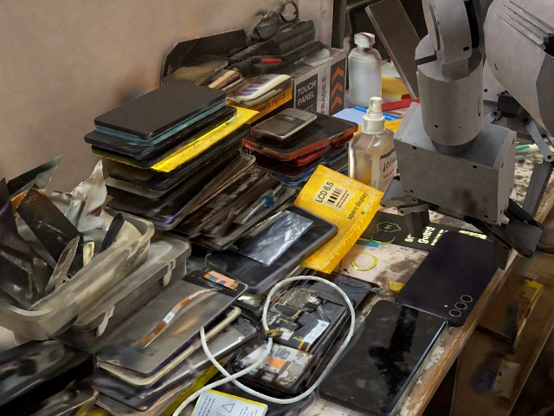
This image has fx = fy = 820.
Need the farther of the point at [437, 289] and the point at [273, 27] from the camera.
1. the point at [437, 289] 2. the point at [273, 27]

2

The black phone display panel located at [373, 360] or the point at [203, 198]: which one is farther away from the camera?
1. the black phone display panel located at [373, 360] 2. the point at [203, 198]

2

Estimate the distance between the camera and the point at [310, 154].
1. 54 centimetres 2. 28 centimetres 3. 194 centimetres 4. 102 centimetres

4

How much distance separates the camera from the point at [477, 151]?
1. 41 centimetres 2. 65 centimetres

2

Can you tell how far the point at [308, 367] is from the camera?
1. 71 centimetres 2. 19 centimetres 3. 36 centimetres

1

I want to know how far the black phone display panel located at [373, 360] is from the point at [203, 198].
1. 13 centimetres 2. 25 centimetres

2

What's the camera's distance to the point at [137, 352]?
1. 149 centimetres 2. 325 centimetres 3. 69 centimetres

3

